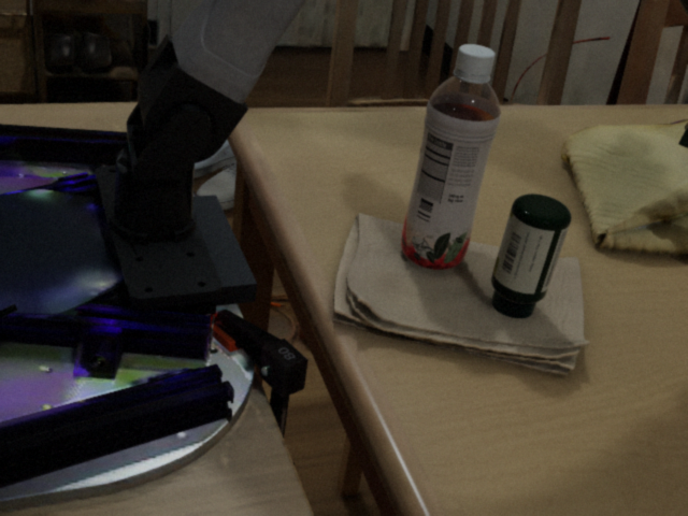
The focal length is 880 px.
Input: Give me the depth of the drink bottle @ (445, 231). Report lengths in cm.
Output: 79.1 centimeters.
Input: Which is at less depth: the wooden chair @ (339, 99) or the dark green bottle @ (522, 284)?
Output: The closer one is the dark green bottle.
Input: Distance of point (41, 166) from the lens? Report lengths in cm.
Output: Approximately 85.2 centimeters.
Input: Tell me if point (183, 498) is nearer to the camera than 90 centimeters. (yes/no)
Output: Yes.
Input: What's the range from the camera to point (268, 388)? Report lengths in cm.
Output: About 179.5 centimeters from the camera.
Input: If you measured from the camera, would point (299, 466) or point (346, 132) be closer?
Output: Point (346, 132) is closest.
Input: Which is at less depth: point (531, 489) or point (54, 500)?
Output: Point (54, 500), it seems.
